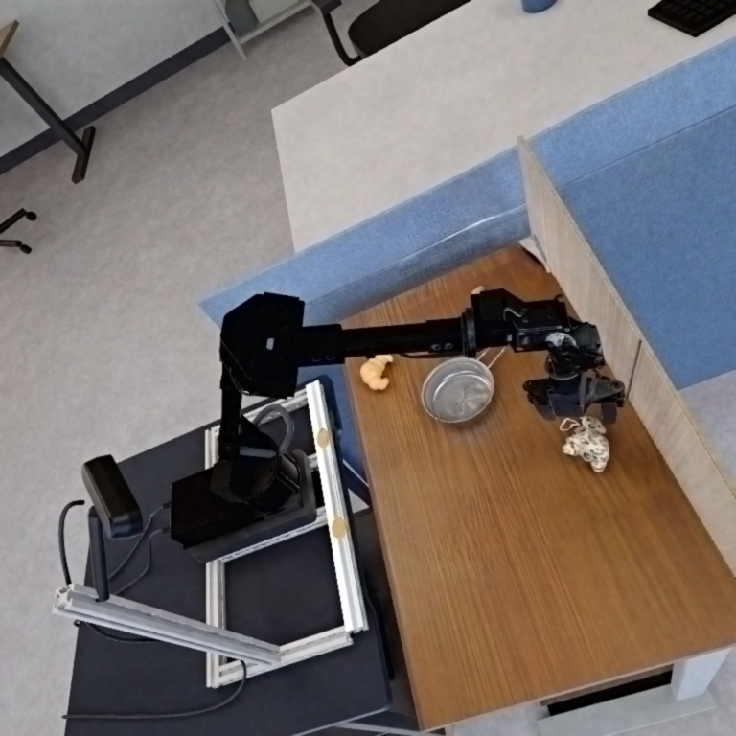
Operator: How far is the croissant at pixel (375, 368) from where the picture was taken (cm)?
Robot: 83.8
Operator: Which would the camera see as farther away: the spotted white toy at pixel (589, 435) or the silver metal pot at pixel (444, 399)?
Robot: silver metal pot
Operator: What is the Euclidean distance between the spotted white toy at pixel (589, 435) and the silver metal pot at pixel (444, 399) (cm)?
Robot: 20.9
